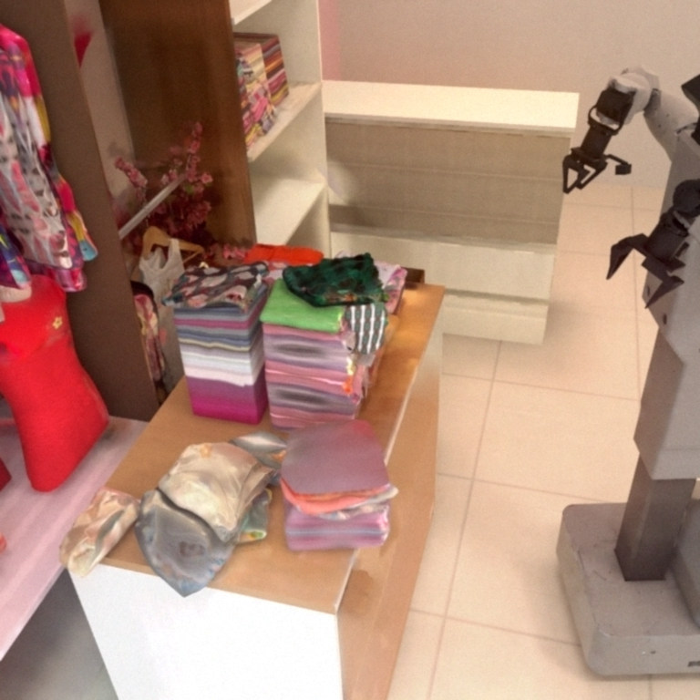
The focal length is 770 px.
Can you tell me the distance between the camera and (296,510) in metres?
1.482

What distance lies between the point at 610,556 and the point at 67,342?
1707 millimetres

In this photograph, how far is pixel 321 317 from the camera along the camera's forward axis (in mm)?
1603

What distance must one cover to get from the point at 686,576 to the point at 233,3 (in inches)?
86.99

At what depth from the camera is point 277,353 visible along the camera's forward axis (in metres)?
1.673

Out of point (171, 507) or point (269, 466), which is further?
point (269, 466)

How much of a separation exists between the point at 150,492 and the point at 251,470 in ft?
0.683

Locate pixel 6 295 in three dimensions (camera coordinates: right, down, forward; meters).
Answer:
(-0.753, -0.119, 1.700)

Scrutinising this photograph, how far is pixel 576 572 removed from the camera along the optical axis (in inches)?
94.07

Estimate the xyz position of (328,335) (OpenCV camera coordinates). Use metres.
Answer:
(-0.045, -0.029, 1.610)

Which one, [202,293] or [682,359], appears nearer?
[202,293]

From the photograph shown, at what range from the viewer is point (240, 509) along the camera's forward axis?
1.536m

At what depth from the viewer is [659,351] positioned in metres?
1.949

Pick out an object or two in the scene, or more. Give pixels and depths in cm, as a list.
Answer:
- lime green shirt (285, 305): 164.4 cm
- green plaid shirt (311, 282): 169.4 cm

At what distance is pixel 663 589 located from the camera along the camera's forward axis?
228.9 cm

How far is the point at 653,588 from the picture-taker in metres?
2.296

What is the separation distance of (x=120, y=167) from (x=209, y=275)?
0.811 metres
